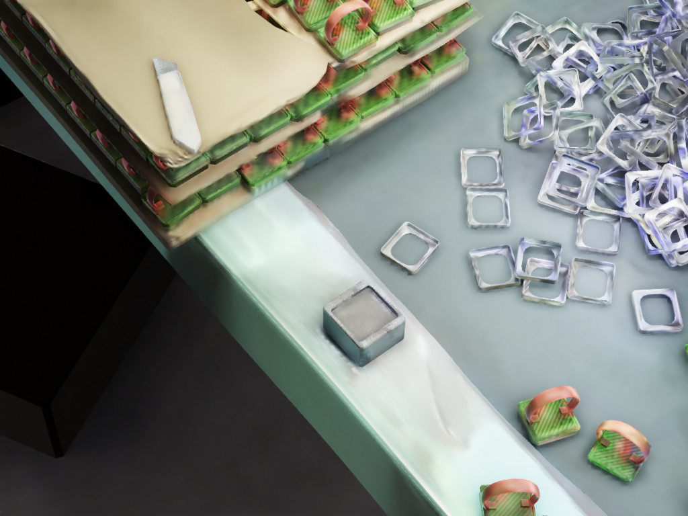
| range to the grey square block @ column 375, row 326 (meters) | 1.49 |
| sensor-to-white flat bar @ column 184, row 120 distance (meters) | 1.50 |
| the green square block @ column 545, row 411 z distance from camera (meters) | 1.47 |
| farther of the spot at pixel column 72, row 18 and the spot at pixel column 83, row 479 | spot at pixel column 83, row 479 |
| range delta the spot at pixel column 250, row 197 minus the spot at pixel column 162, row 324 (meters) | -0.80 |
